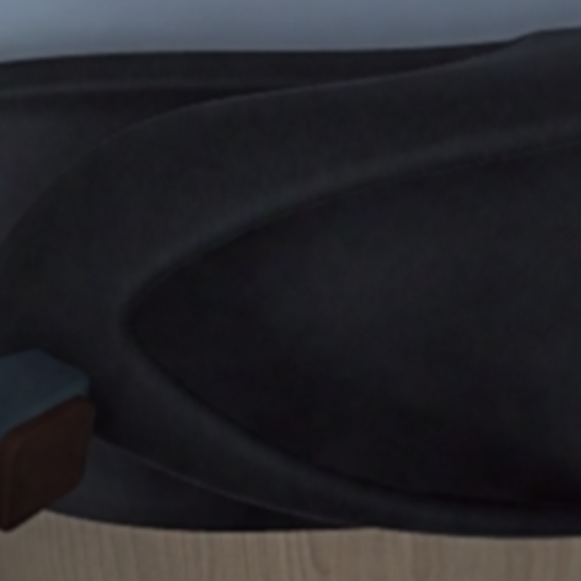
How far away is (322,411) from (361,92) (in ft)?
0.275

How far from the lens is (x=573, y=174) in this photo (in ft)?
0.457

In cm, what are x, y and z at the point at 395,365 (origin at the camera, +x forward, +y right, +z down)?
(16.2, 2.3, 1.7)

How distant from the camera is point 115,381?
112 mm

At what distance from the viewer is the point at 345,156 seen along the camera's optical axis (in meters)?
0.100

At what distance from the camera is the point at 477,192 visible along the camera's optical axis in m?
0.142

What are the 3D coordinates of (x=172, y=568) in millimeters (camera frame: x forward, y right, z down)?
(416, -72, 168)

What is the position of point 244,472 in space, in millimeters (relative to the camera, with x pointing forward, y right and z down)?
(118, -8, 31)

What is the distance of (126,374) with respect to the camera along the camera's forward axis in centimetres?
11.1

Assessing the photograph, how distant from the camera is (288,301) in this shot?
156 millimetres

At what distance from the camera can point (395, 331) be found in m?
0.157

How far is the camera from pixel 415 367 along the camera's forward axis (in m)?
0.162

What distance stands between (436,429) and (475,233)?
0.048m

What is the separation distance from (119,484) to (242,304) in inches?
2.23

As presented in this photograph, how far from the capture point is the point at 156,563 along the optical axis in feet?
1.359

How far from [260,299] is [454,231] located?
4.2cm

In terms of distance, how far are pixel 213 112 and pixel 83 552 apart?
14.53 inches
